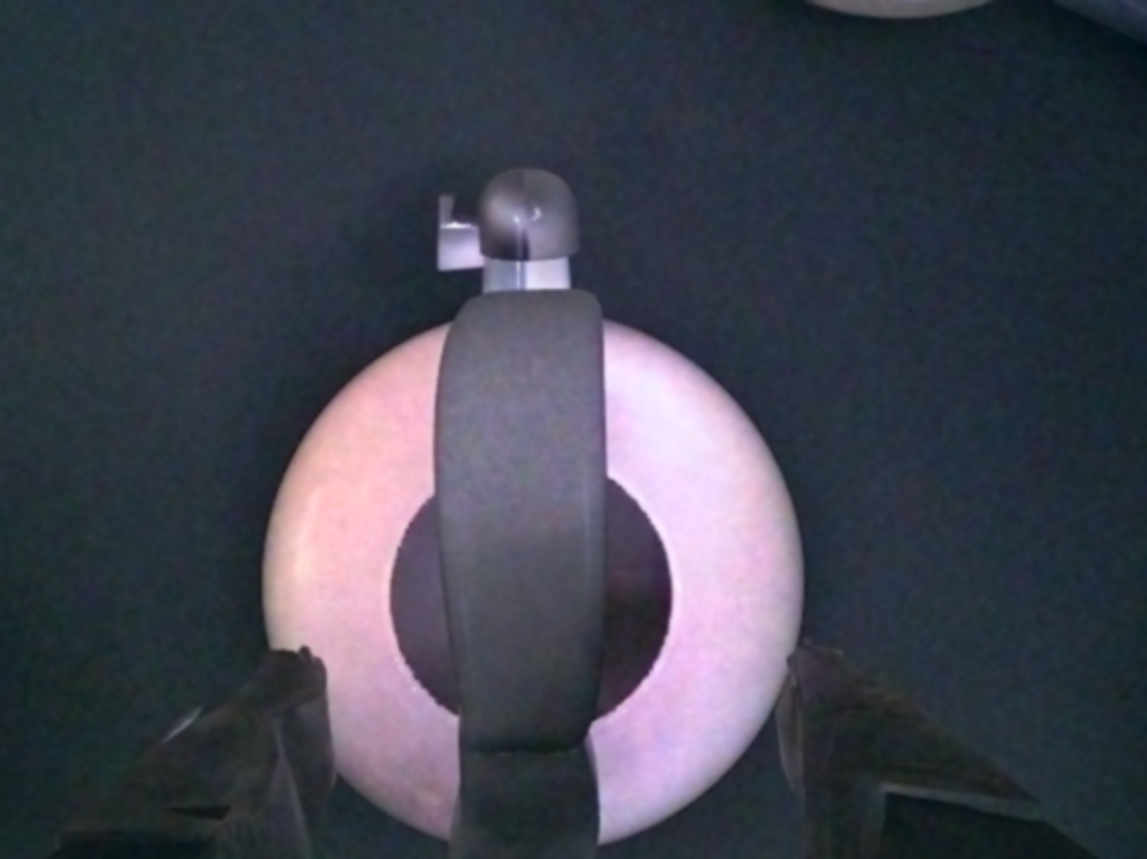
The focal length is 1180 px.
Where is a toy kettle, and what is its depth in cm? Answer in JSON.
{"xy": [624, 537], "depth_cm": 28.6}
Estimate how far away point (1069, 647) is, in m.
0.288
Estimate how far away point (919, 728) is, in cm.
10.4
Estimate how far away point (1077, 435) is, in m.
0.289
